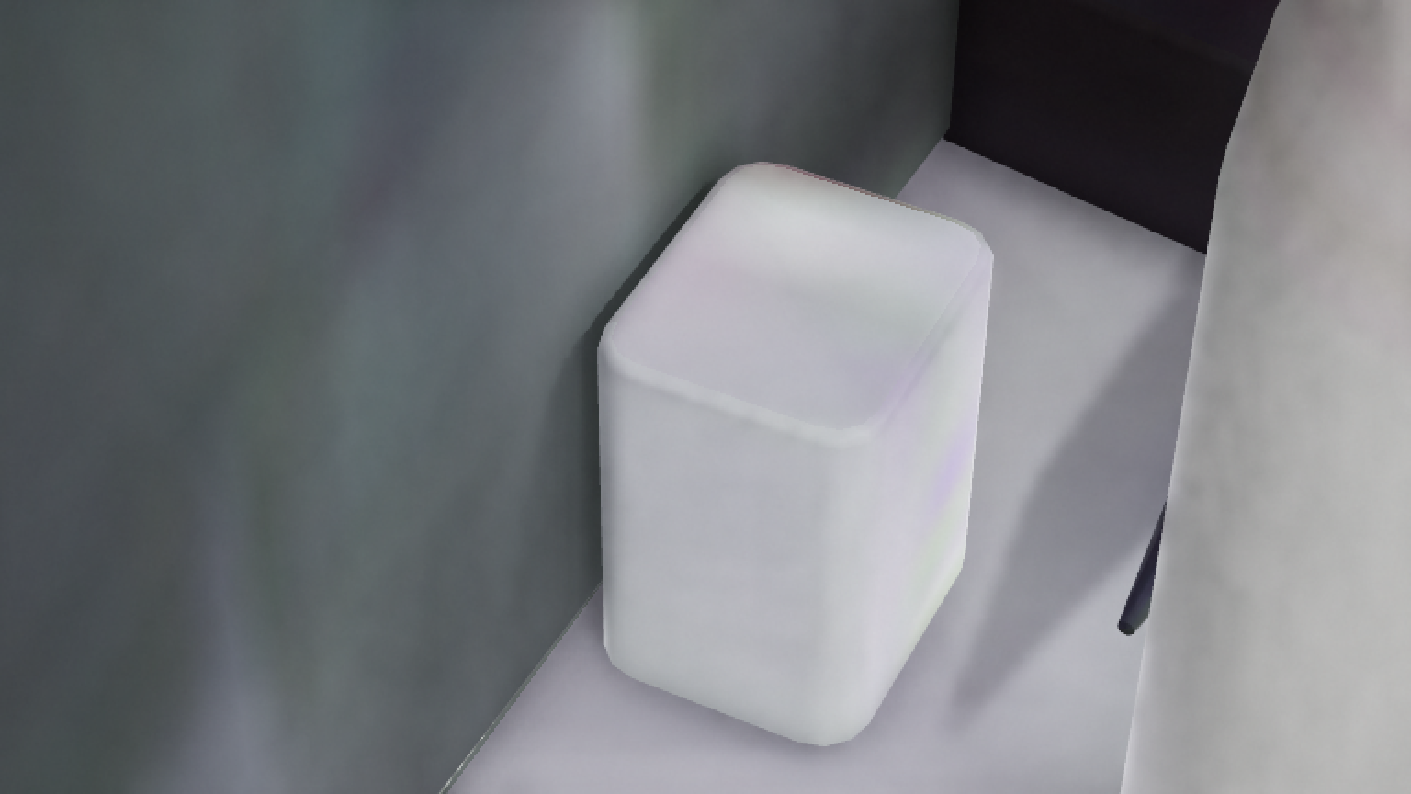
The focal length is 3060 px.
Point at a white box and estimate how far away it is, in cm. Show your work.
Pixel: (779, 453)
Opposite edges: (754, 725), (808, 172)
Size in pixels = sqrt((808 - 754)^2 + (725 - 172)^2) = 556 px
True size: about 6.2 cm
Distance = focal length * true size / size in pixels = 3060 * 6.2 / 556 = 34.1 cm
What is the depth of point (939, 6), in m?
0.394
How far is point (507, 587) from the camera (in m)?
0.329
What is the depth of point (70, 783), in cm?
25.6
